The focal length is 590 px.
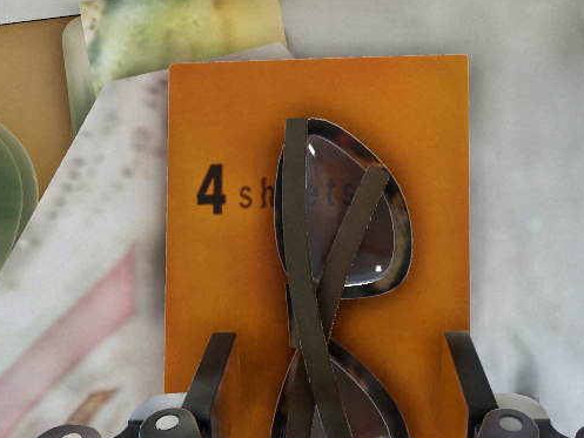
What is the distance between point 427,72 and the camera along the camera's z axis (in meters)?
0.183

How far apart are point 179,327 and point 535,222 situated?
0.410 ft

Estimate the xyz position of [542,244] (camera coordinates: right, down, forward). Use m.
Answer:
(0.088, 0.009, 0.200)

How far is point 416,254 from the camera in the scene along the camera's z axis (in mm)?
184

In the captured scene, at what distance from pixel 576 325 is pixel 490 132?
74 mm

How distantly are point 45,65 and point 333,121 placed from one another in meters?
0.117

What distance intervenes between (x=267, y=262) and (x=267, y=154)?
0.034 metres

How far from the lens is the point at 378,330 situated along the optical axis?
0.606 feet

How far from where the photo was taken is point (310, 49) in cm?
20.6

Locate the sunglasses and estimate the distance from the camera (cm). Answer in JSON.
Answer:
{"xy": [320, 187], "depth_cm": 17.9}

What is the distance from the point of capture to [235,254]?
0.188 meters

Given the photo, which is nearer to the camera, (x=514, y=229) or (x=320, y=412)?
(x=320, y=412)

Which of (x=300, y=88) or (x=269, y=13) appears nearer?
(x=300, y=88)

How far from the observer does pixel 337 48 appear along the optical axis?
0.205m

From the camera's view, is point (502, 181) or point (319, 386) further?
point (502, 181)

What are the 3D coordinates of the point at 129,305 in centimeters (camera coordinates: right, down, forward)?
(-5.4, 2.9, 20.3)

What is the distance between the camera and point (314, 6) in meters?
0.206

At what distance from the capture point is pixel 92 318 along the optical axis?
0.661ft
